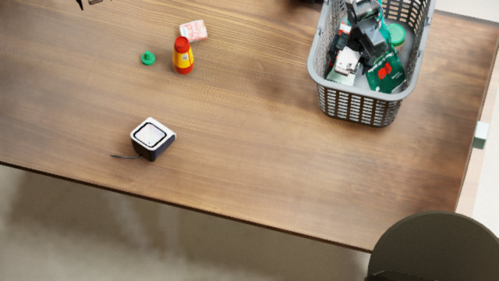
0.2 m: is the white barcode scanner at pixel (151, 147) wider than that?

No

